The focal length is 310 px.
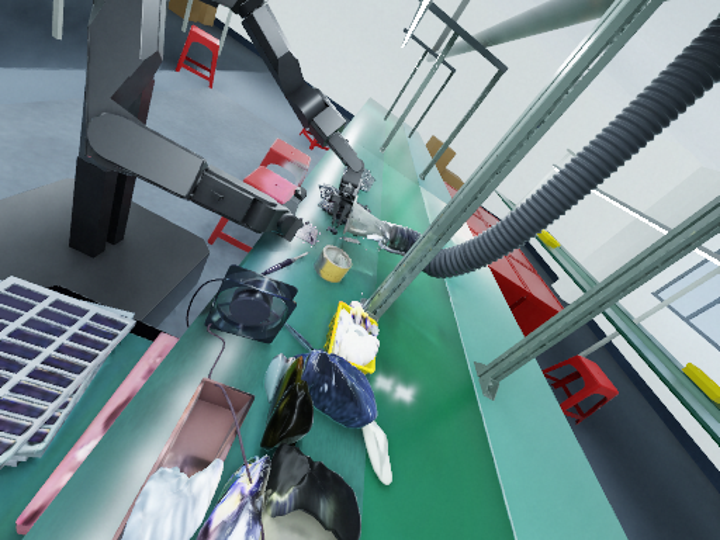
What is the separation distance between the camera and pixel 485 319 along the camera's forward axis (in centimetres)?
124.3

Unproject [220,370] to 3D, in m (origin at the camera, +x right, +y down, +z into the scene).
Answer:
(-0.229, 0.165, 0.504)

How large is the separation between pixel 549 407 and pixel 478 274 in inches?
28.90

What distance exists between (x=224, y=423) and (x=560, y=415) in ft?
3.490

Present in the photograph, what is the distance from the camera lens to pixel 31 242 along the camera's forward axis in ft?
3.235

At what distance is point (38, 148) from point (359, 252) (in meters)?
1.834

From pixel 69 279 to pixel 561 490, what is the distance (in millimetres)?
1516

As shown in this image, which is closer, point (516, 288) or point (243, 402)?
point (243, 402)

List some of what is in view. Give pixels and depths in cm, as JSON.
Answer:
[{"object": "white bag", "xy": [184, 505], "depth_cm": 32.0}, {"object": "white cloth", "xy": [369, 348], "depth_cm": 64.4}, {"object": "black square fan", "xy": [256, 311], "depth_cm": 53.8}, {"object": "dark blue bag", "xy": [356, 400], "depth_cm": 51.5}]

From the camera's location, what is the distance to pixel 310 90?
40.85 inches

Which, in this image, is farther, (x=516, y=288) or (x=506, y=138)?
(x=516, y=288)

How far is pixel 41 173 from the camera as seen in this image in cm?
149.3

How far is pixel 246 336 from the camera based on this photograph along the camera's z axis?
1.884 feet

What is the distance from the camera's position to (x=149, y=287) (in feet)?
3.606

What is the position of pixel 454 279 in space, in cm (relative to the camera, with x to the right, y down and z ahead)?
(42.5, 4.1, 137.9)

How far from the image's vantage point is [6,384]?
1.815ft

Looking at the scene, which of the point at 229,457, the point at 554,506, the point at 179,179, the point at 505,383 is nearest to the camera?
the point at 229,457

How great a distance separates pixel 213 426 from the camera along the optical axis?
438 mm
